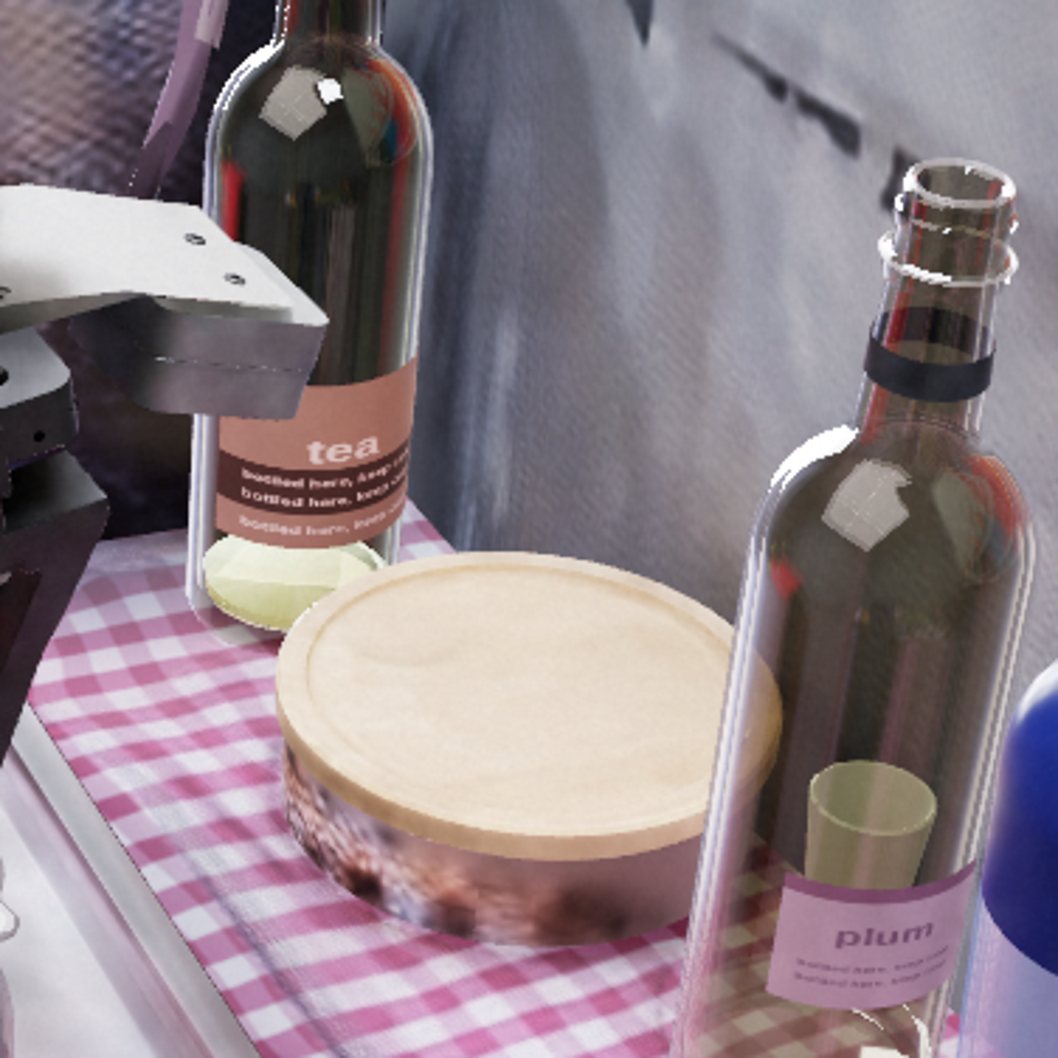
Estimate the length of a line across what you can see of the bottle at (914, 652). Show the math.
Real size: about 7.2 cm
Endpoints: (737, 615), (1018, 675)
Size in pixels = sqrt((1018 - 737)^2 + (675 - 615)^2) = 287 px
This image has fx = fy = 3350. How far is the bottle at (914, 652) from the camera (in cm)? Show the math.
Distance from the camera = focal length * real size / size in pixels = 3350 * 7.2 / 287 = 84.0 cm
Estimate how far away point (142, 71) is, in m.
1.091
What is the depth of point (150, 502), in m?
1.187
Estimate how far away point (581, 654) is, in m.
1.053
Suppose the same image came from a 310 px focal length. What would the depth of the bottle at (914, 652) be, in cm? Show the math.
Distance from the camera = focal length * real size / size in pixels = 310 * 7.2 / 287 = 7.8 cm
